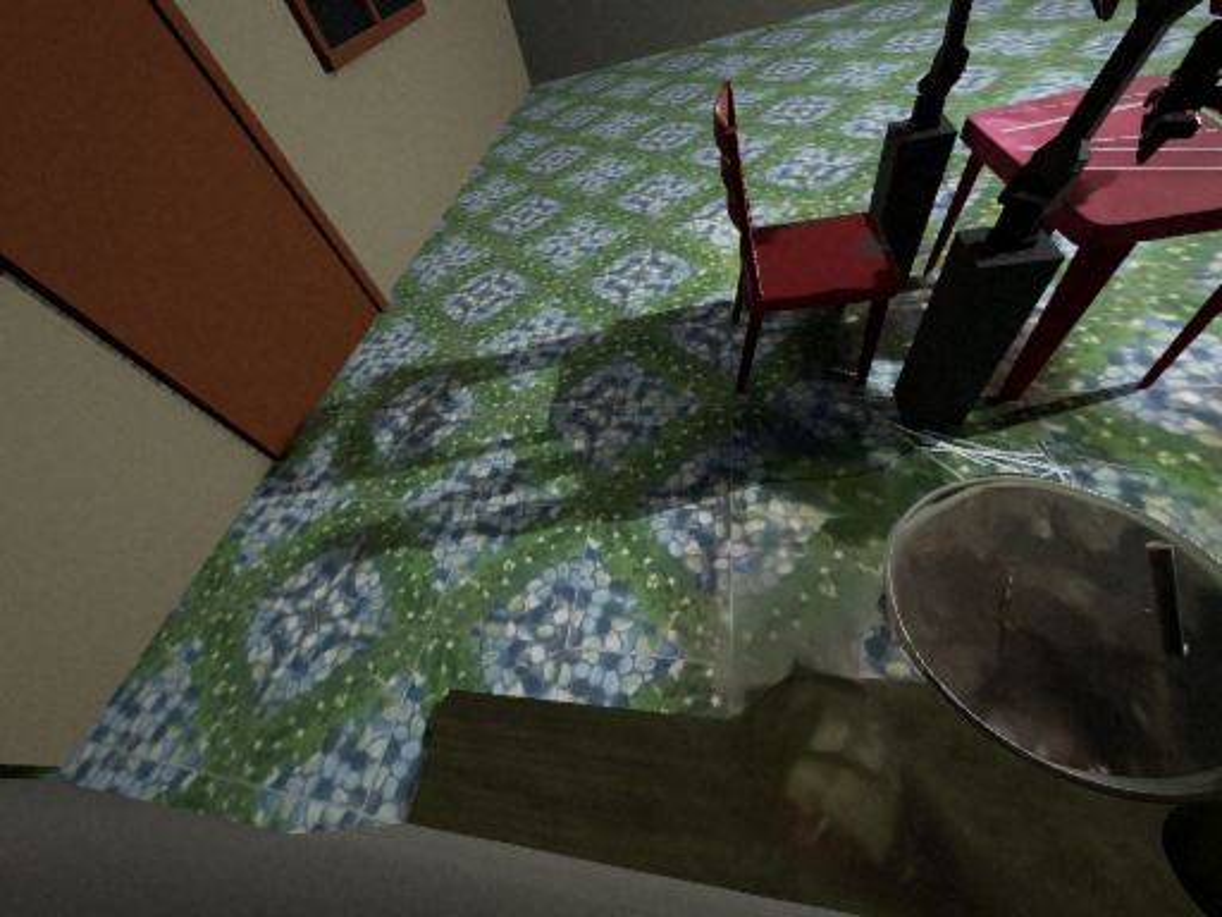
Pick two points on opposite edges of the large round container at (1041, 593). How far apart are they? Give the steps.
Physical size ≈ 55.8 cm
Opposite edges: (1052, 480), (1052, 773)
Size in the image = 773 − 480 = 293 px
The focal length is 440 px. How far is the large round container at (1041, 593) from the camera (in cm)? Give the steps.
Depth = focal length × physical size / size in the image = 440 × 55.8 / 293 = 83.8 cm
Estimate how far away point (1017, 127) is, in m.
1.130
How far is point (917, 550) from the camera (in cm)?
92.9
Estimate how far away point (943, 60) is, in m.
1.116
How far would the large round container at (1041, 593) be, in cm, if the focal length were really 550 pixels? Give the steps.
Depth = focal length × physical size / size in the image = 550 × 55.8 / 293 = 104.7 cm
